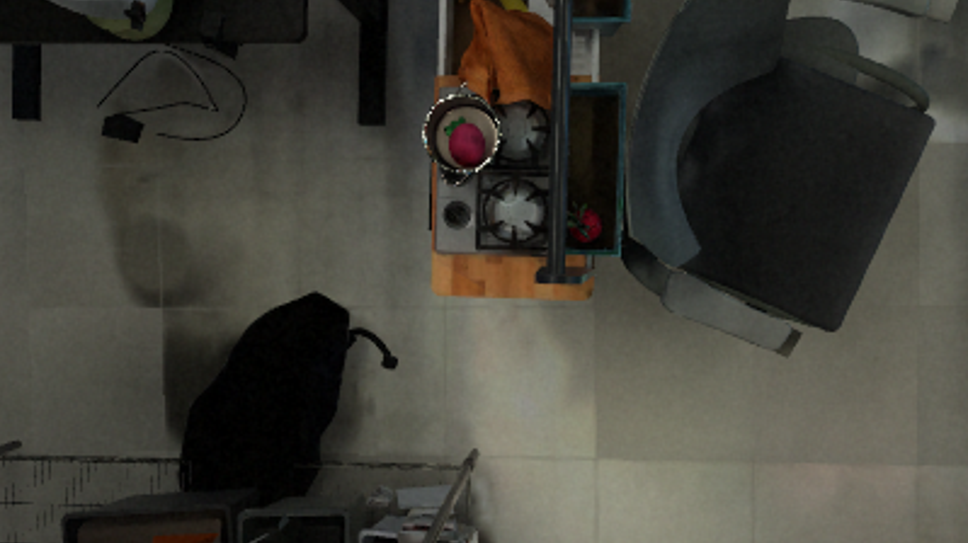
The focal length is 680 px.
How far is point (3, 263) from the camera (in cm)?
193.0
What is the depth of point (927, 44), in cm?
166.8
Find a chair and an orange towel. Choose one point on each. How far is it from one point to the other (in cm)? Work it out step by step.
Chair: pixel (813, 192), depth ≈ 127.1 cm
Orange towel: pixel (520, 66), depth ≈ 108.6 cm
Gap across the image ≈ 58.1 cm
Depth gap = 127.1 - 108.6 = 18.5 cm
Straight-line distance = √(gap across the image² + depth gap²) = √(58.1² + 18.5²) = 61.0 cm
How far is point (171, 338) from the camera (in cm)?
188.6
